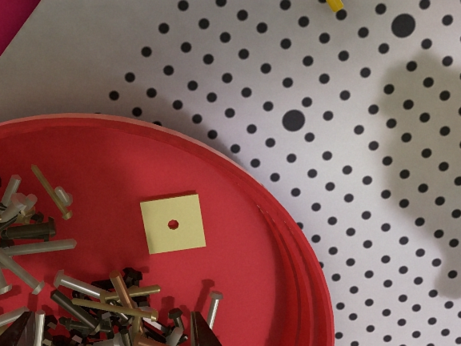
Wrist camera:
From the wrist cam's point of view, where is the surface at <276, 53> relative to the gripper's aim, horizontally and vertically?
a) right 4 centimetres and down 6 centimetres b) left 4 centimetres and down 6 centimetres c) left 4 centimetres and up 6 centimetres d) right 4 centimetres and up 6 centimetres
Answer:
d) right 4 centimetres and up 6 centimetres
I want to touch the surface at <55, 23>. How should I move, in my own frame?
a) left 1 centimetre, down 7 centimetres and forward 3 centimetres b) left 1 centimetre, up 7 centimetres and forward 3 centimetres
Answer:
b) left 1 centimetre, up 7 centimetres and forward 3 centimetres
Robot, how far forward along the gripper's pointing direction is the surface at <276, 53> from your fingertips?
a) 2 centimetres b) 3 centimetres
Answer:
b) 3 centimetres
